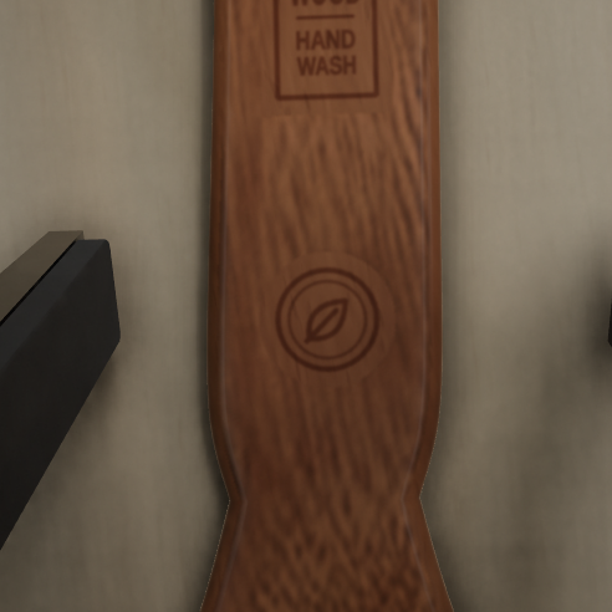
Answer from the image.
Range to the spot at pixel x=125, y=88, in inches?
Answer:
4.5 in
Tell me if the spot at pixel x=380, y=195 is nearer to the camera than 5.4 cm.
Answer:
No
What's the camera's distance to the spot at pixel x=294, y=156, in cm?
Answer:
10.2 cm
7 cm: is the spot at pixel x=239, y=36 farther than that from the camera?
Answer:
Yes
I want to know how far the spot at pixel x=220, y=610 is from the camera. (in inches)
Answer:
4.0 in
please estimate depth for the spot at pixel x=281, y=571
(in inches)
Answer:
4.0 in
